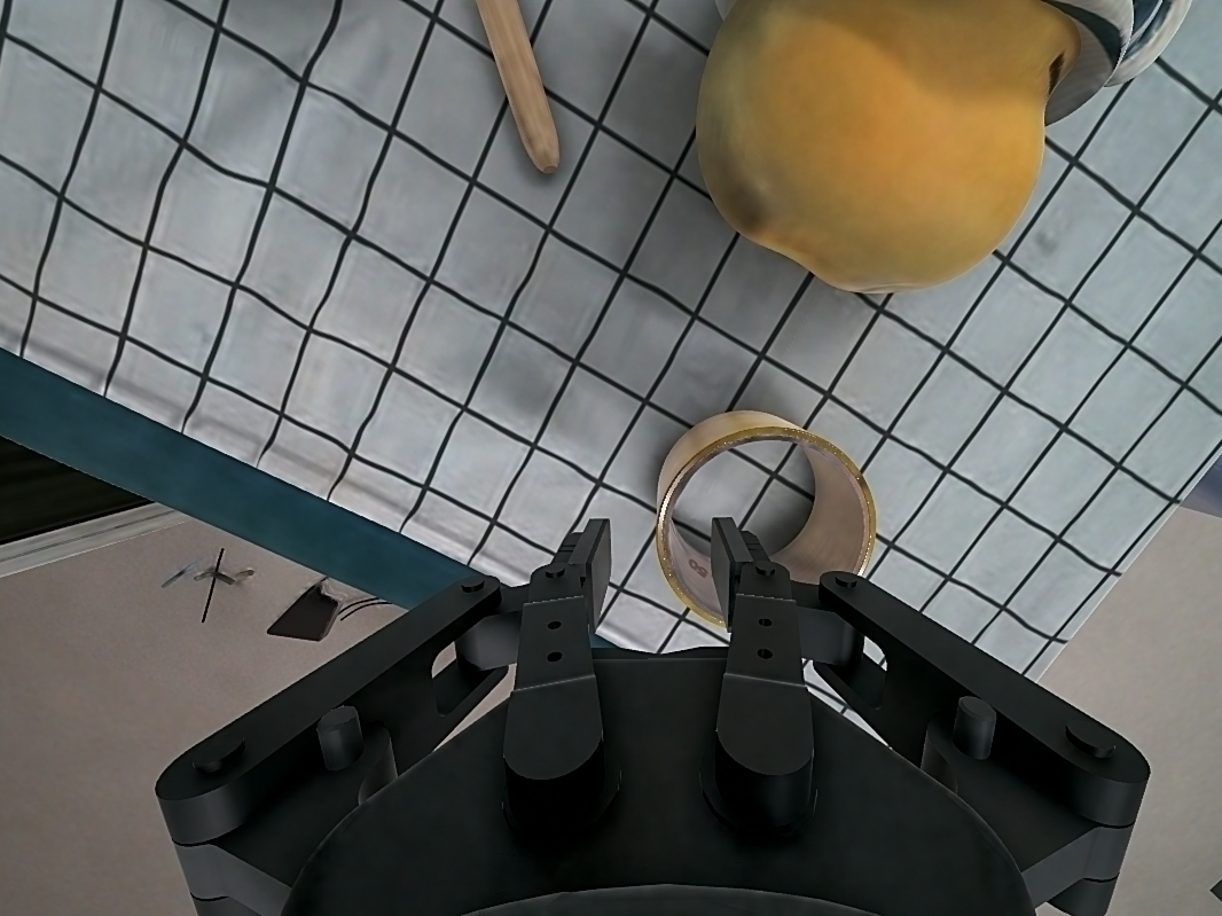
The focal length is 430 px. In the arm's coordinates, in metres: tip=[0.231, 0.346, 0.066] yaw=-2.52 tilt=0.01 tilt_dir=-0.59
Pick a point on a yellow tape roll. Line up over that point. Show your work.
Yellow tape roll: at (840, 524)
Going straight down, the gripper lands at: (661, 528)
Error right in the image ≈ 0.081 m
Error up in the image ≈ -0.007 m
Image right, in the arm's axes = (cos(yaw), sin(yaw)) = (cos(-2.52), sin(-2.52)) = (-0.813, -0.582)
Image up, in the arm's axes = (-sin(yaw), cos(yaw)) = (0.582, -0.813)
Move = error right × image right + error up × image up = 0.081 × (-0.813, -0.582) + (-0.007) × (0.582, -0.813) = (-0.070, -0.041) m
New position = tip + move = (0.231, 0.346) + (-0.070, -0.041) = (0.161, 0.305) m
Distance to move = √((-0.070)² + (-0.041)²) = 0.081 m
Lined up already (within 0.02 m)? 0.081 ≥ 0.02, so no
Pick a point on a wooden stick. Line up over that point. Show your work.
Wooden stick: at (521, 80)
Going straight down, the gripper lands at: (661, 528)
Error right in the image ≈ -0.054 m
Error up in the image ≈ 0.172 m
Image right, in the arm's axes = (cos(yaw), sin(yaw)) = (cos(-2.52), sin(-2.52)) = (-0.813, -0.582)
Image up, in the arm's axes = (-sin(yaw), cos(yaw)) = (0.582, -0.813)
Move = error right × image right + error up × image up = -0.054 × (-0.813, -0.582) + 0.172 × (0.582, -0.813) = (0.144, -0.108) m
New position = tip + move = (0.231, 0.346) + (0.144, -0.108) = (0.375, 0.238) m
Distance to move = √(0.144² + (-0.108)²) = 0.180 m
Lined up already (within 0.02 m)? 0.180 ≥ 0.02, so no
